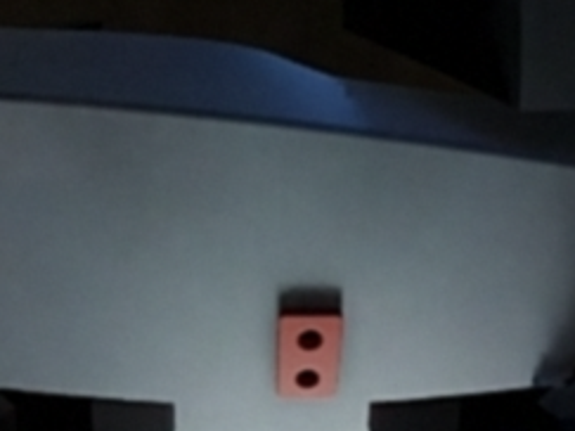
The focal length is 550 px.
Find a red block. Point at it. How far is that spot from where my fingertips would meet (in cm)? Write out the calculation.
Where the fingertips would meet: pixel (271, 415), depth ≈ 18.0 cm
Red block: pixel (296, 351), depth ≈ 21.3 cm
Ahead = object depth − fingertip depth = 21.3 − 18.0 = 3.3 cm
Right of the fingertips ≈ 1.1 cm
Down from the fingertips ≈ -1.4 cm
Distance = √(ahead² + right² + down²) = √(3.3² + 1.1² + (-1.4)²) = 3.7 cm
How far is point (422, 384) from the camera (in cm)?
22.8
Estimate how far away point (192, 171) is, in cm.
19.5
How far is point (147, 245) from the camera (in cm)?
20.5
